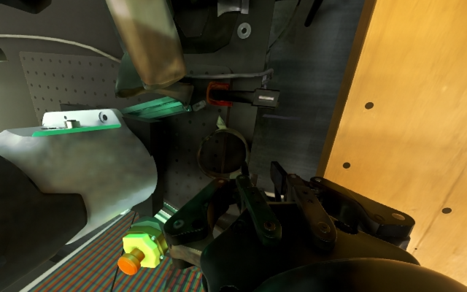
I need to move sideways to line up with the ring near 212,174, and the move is 0.06 m to the left.
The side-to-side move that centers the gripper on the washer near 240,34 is 0.02 m to the left.
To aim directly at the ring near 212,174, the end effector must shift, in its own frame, down.
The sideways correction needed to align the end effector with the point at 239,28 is 0.02 m to the left.
